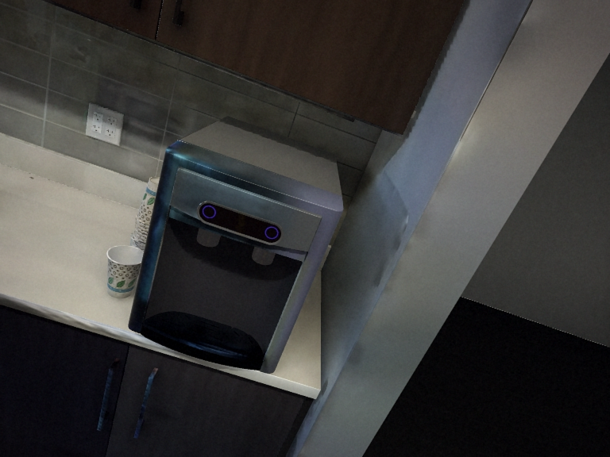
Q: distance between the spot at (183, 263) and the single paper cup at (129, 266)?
~14.5 centimetres
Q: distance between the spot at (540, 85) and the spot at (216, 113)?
~96.4 centimetres
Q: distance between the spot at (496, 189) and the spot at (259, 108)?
~83.9 centimetres
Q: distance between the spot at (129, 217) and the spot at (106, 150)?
~25.3 centimetres
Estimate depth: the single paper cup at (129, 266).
~91.6 centimetres
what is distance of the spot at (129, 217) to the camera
~132.8 centimetres
